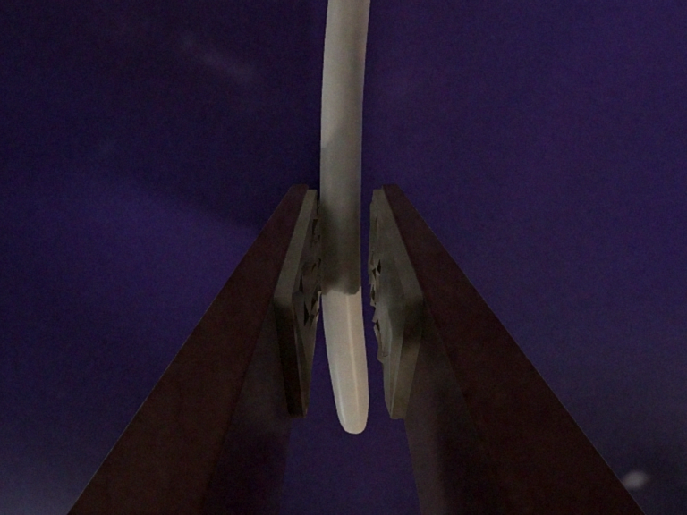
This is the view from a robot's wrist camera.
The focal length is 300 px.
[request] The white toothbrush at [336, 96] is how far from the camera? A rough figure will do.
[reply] 6 centimeters
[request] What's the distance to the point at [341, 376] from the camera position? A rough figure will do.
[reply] 7 centimeters
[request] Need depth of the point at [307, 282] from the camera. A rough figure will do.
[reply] 4 centimeters
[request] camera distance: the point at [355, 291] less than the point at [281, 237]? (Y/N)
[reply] N
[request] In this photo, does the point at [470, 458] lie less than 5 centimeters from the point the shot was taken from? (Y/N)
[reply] Y
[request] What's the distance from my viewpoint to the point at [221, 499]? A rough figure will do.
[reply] 2 centimeters
